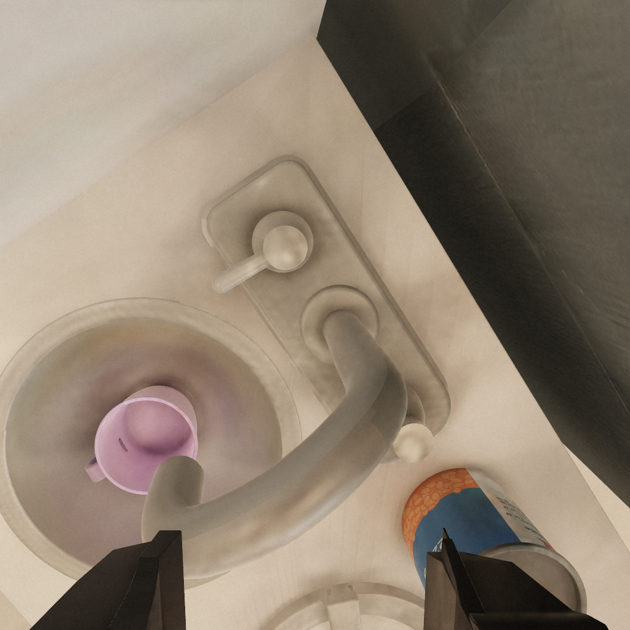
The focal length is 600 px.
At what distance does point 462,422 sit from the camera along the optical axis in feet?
1.06

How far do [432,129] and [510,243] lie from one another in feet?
0.32

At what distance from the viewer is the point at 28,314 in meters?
0.30

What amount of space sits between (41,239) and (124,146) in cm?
7.1

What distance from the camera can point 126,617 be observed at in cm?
8.2

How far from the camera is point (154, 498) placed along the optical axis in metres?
0.19

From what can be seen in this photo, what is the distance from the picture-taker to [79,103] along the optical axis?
6.88 inches

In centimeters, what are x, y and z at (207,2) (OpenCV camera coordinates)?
(-2.9, -8.5, 16.4)

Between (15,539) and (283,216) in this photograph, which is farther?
(15,539)

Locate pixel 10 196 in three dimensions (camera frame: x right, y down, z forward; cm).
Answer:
(-11.0, -4.3, 21.9)

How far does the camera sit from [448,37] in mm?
294

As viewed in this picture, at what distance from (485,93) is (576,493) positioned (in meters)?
0.22

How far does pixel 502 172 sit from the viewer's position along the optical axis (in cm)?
34.0

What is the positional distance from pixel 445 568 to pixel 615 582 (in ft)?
1.03

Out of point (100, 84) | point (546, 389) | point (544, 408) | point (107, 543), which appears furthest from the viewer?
point (544, 408)

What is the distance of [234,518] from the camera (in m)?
0.15

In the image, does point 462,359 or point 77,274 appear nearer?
point 77,274

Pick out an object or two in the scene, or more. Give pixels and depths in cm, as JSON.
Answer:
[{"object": "purple cup", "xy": [135, 426], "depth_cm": 36.3}, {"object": "spout", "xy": [268, 527], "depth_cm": 15.0}, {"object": "tap handle", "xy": [290, 239], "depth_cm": 23.8}]
